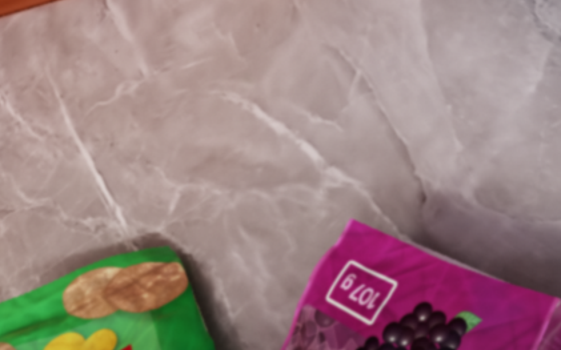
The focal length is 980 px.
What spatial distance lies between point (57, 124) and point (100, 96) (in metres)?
0.042

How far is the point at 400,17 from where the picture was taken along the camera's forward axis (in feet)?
1.995

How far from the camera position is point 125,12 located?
78.7cm

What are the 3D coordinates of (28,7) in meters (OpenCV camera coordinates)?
(-0.219, -0.149, 0.907)

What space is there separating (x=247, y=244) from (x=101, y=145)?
17.4 centimetres

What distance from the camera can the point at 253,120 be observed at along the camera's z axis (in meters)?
0.649

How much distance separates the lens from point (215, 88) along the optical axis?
2.247ft

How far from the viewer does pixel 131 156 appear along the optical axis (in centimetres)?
70.7

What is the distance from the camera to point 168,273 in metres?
0.616

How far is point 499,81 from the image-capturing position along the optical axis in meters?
0.541

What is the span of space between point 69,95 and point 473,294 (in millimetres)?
442

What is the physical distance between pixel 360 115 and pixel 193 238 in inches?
5.27

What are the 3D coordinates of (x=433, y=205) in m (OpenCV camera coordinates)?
(0.084, 0.017, 0.536)

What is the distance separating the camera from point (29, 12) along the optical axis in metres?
0.870

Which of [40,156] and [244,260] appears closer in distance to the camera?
[244,260]
